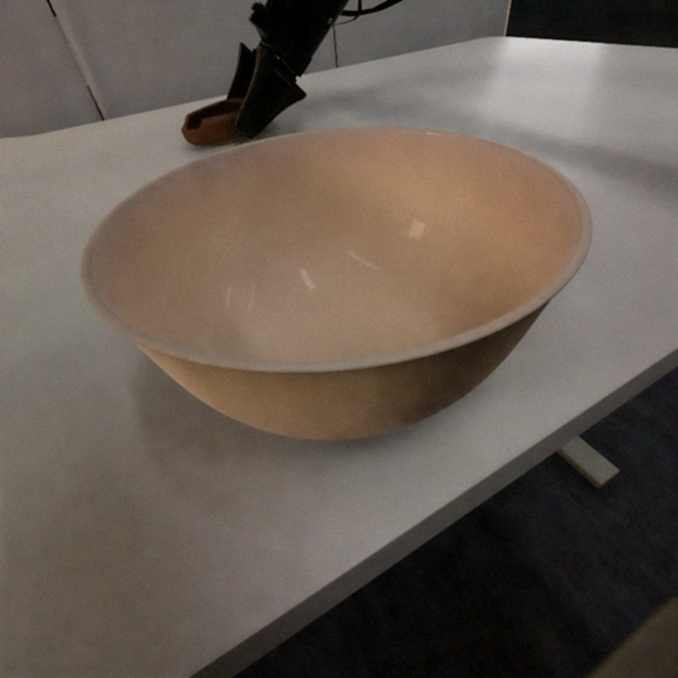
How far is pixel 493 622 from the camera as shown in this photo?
69.5 centimetres

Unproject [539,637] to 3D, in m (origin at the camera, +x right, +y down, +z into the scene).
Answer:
(0.354, 0.526, 0.674)

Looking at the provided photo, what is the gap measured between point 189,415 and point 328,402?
0.313 feet

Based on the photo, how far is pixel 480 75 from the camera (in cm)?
54.8

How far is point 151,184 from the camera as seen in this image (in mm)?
144

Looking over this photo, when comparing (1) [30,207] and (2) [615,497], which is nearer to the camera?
(1) [30,207]

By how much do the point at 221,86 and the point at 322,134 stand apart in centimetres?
57.7

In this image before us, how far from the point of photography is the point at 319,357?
16.6cm

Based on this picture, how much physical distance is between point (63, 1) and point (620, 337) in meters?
0.713

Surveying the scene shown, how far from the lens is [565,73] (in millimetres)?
512

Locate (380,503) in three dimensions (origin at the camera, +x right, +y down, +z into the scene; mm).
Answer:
(13, 53, 123)

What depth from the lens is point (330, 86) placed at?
58.4 centimetres

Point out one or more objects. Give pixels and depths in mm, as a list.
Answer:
- pink bowl (267, 326): 177 mm

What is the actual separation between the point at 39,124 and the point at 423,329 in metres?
0.663

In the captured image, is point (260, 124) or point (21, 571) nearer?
point (21, 571)

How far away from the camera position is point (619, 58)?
549 millimetres

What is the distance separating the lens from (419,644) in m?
0.681

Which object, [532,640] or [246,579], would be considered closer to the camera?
[246,579]
